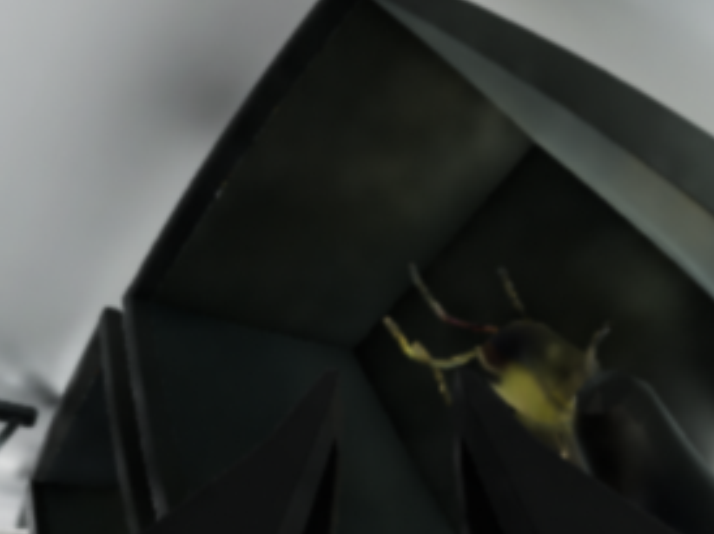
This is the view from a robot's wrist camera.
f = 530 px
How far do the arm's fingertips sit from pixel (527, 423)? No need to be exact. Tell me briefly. My estimate: 7 centimeters.
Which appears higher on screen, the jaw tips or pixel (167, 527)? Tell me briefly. In the picture, the jaw tips appear higher than pixel (167, 527).
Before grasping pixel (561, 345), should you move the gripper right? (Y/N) Y
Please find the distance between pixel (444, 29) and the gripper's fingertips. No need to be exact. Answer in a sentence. The fingertips are 8 centimeters from pixel (444, 29).
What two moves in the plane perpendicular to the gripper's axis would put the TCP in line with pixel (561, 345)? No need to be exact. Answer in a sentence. It's 5 centimeters to the right and 2 centimeters down.
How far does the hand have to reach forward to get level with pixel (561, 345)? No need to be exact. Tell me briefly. About 4 centimeters, forward only.
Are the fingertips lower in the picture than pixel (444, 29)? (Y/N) Y.
